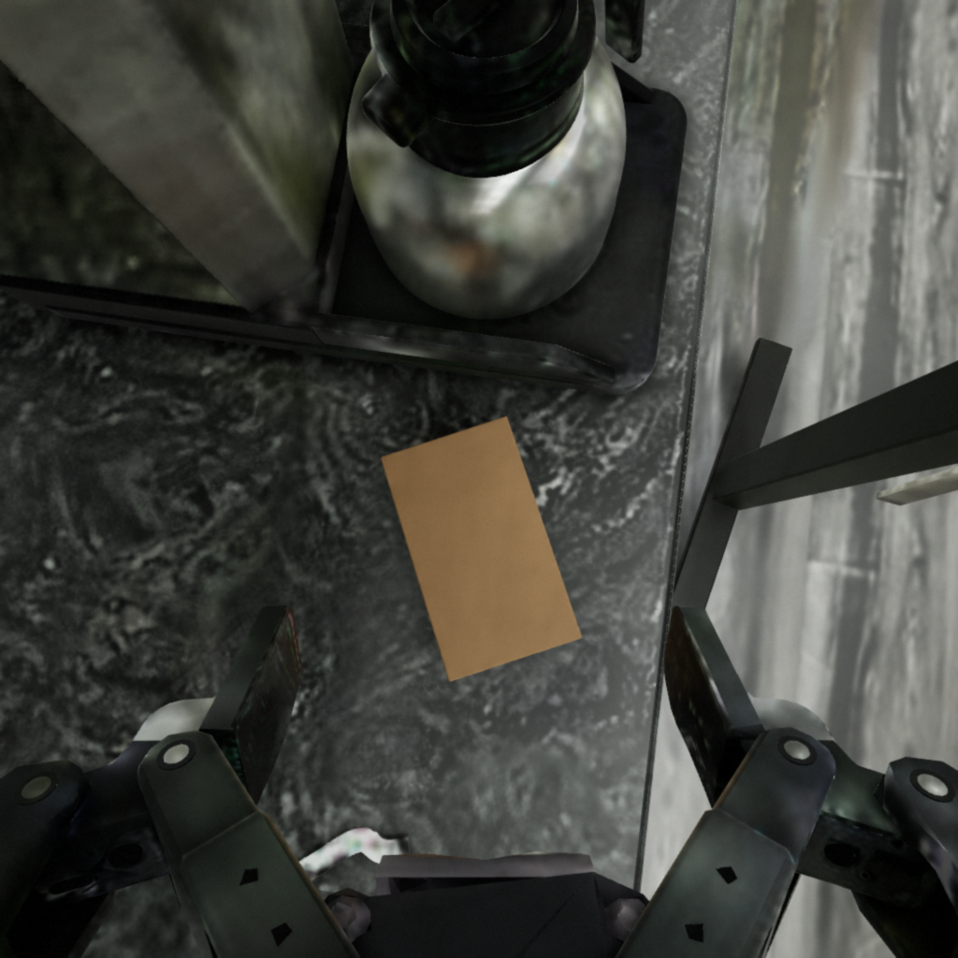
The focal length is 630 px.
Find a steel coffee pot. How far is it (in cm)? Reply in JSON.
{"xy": [460, 194], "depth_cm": 32.2}
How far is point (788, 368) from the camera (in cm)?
132.5
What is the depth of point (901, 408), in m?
0.66
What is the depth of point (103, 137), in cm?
24.4
